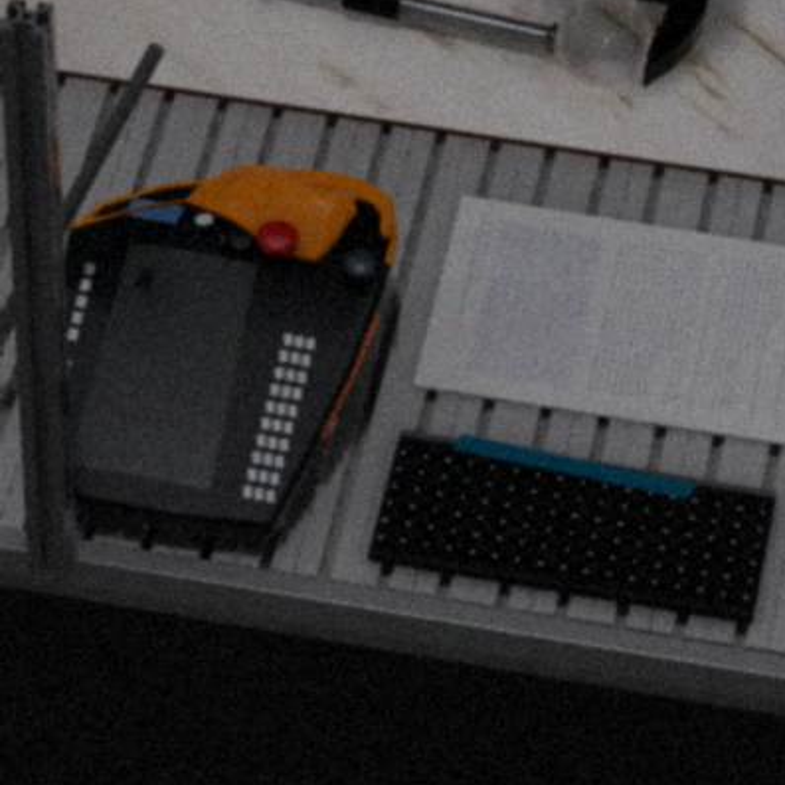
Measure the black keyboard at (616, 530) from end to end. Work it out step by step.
True size ≈ 28.9 cm
Endpoints: (384, 492), (765, 555)
Size in the image = √((765 - 384)² + (555 - 492)²) = 386 px
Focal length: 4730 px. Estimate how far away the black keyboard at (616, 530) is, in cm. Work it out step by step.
Depth = focal length · true size / size in the image = 4730 · 28.9 / 386 = 354.1 cm
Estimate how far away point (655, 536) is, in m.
3.536
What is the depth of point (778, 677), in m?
3.481
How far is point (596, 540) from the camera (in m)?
3.535
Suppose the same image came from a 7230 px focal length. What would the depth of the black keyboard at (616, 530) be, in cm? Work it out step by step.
Depth = focal length · true size / size in the image = 7230 · 28.9 / 386 = 541.3 cm
